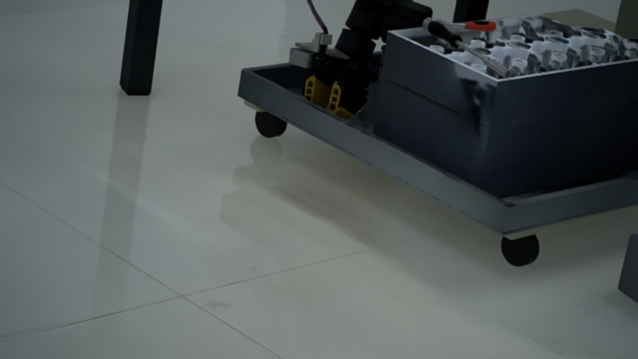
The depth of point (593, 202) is 2.71 m.
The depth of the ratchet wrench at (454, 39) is 2.73 m.
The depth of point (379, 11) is 2.86 m.
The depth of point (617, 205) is 2.75 m.
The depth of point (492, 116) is 2.63 m.
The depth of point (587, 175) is 2.84 m.
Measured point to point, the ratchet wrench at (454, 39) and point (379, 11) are 0.18 m apart.
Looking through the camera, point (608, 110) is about 2.81 m away.
